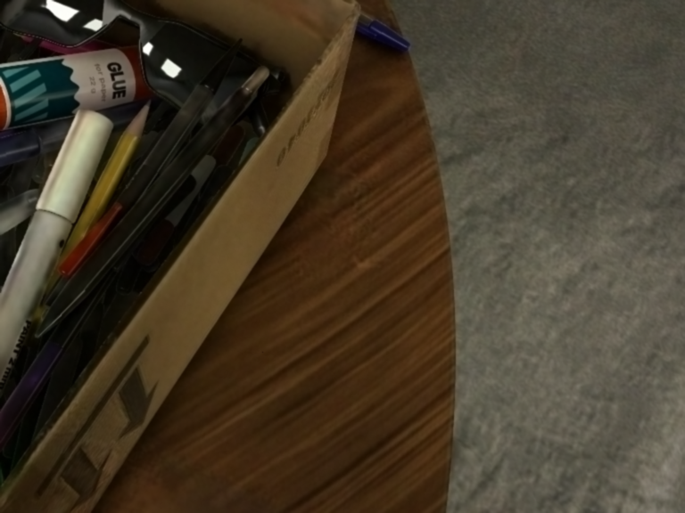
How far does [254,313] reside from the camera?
37.4cm

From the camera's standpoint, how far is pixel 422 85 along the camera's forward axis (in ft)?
3.464

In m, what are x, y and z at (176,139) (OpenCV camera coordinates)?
(-0.067, -0.047, 0.327)

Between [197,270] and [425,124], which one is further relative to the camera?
[425,124]

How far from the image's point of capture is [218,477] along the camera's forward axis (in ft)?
1.115

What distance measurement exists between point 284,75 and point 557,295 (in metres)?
0.657

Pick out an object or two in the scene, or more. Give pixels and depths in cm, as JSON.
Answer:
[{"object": "dark ballpoint pen", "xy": [180, 132], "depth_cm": 32.8}, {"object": "dark grey pointed rod", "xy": [192, 150], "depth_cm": 32.8}]

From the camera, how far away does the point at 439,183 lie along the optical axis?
0.418 meters

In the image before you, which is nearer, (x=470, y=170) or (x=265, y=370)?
(x=265, y=370)

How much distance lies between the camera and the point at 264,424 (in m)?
0.352

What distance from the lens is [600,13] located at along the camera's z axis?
46.74 inches

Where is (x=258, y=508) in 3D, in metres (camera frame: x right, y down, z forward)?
(-0.035, 0.105, 0.336)

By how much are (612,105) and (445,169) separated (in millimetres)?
282

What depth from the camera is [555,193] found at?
1014mm

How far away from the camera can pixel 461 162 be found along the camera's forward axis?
100.5cm

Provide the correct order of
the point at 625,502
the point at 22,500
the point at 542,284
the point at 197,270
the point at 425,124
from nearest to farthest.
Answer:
the point at 22,500 < the point at 197,270 < the point at 425,124 < the point at 625,502 < the point at 542,284

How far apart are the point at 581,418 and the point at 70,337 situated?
2.353 ft

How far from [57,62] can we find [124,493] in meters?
0.184
